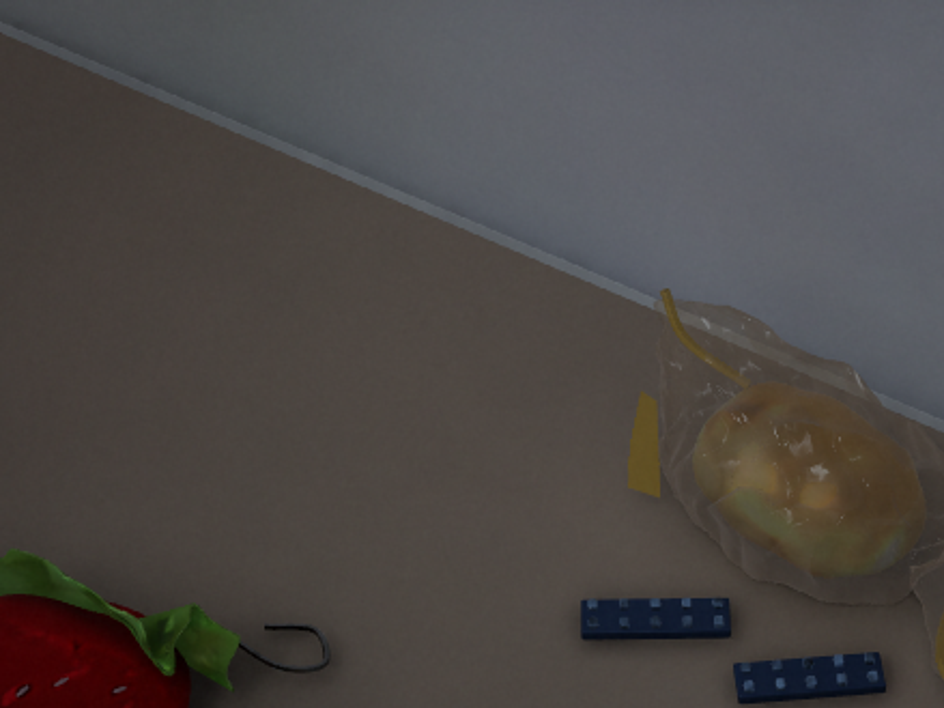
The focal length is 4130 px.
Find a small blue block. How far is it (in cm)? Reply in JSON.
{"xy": [790, 674], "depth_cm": 148.7}
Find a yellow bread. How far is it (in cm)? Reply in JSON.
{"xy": [779, 422], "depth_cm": 150.7}
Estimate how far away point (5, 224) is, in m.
1.658
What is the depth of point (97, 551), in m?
1.533
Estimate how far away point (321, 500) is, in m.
1.552
